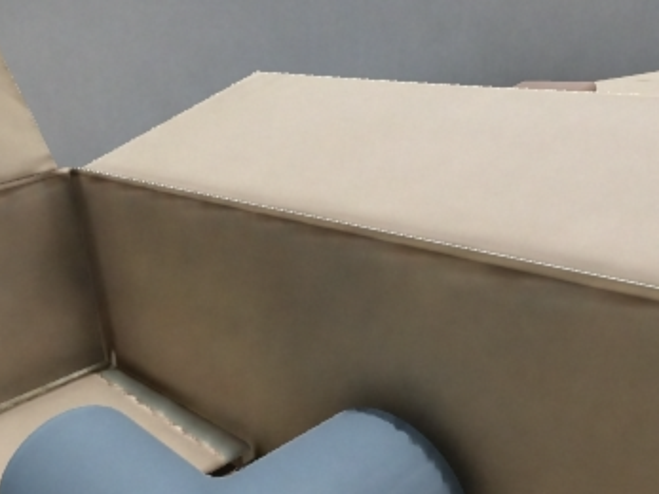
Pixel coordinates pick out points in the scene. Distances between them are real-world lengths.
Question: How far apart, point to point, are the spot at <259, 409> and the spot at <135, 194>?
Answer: 1.8 inches

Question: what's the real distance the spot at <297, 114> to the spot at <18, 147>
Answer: 2.3 inches

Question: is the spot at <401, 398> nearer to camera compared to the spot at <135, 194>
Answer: Yes

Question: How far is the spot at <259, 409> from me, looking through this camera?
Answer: 5.0 inches

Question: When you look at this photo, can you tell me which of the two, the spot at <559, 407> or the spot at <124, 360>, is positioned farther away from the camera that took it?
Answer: The spot at <124, 360>

